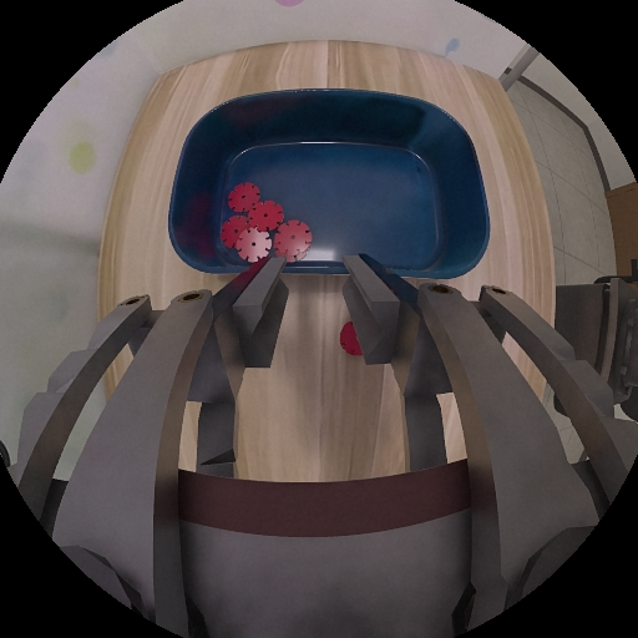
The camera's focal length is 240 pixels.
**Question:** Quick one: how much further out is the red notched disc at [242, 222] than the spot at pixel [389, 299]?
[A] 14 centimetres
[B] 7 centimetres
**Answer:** A

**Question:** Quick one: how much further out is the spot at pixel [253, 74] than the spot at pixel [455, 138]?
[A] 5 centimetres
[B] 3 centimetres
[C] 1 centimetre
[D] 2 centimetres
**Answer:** A

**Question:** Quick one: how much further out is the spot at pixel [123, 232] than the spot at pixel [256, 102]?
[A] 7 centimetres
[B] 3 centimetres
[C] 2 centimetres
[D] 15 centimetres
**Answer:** A

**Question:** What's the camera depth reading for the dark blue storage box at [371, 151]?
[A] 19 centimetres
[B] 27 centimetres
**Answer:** A

